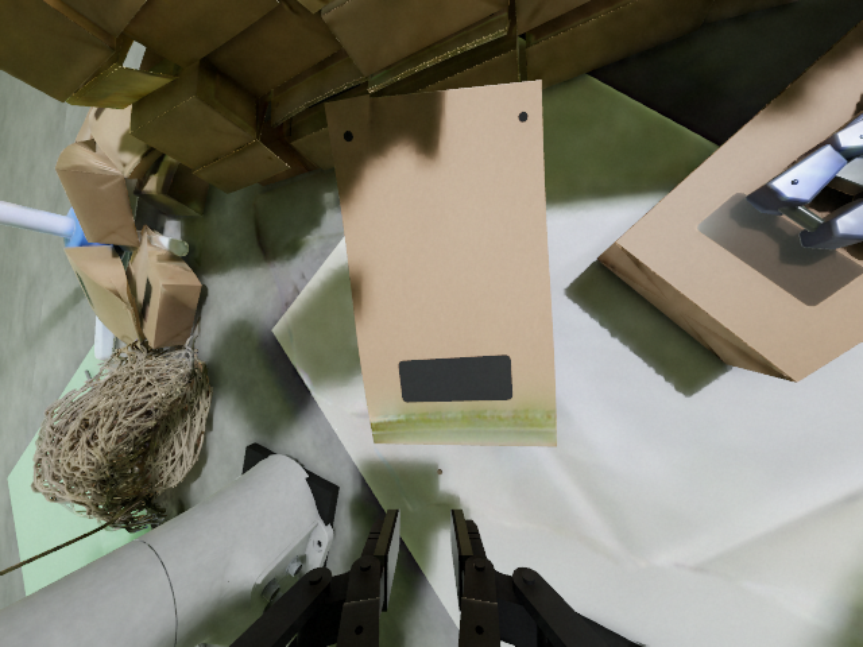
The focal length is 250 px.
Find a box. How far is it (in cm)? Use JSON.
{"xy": [167, 298], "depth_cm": 40.8}
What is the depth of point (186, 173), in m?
0.433
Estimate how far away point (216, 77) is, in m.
0.242
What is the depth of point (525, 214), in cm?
16.0
